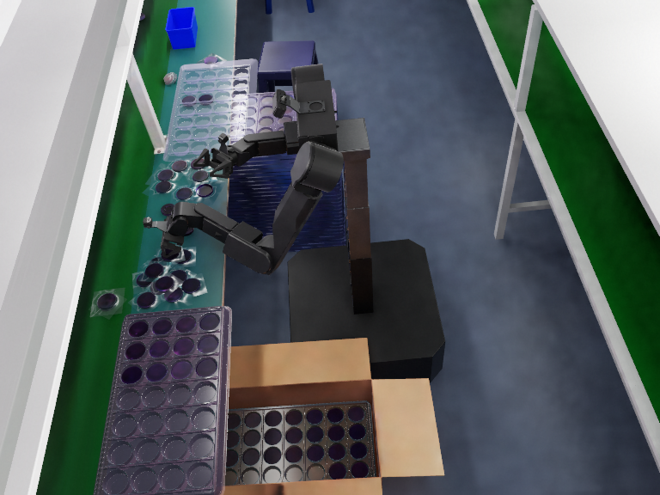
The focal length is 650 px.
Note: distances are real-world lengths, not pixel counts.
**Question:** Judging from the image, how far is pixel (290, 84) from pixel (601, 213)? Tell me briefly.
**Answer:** The distance from pixel (290, 84) to pixel (601, 213) is 2.14 m.

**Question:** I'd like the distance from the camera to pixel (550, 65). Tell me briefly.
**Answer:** Along the camera's viewing axis, pixel (550, 65) is 2.81 m out.

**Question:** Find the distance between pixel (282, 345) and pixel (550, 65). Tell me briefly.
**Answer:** The distance separating pixel (282, 345) and pixel (550, 65) is roughly 1.65 m.

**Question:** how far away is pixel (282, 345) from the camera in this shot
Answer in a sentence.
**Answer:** Relative to the camera, pixel (282, 345) sits at a depth of 2.56 m.

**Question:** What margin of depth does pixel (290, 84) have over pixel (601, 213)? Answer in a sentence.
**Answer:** How much farther pixel (290, 84) is than pixel (601, 213) from the camera: 1.58 m.

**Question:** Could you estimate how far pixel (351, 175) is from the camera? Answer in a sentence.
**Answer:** As far as I can tell, pixel (351, 175) is 2.08 m from the camera.

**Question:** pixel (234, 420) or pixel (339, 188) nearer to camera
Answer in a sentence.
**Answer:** Comparing pixel (234, 420) with pixel (339, 188), the nearer to the camera is pixel (234, 420).

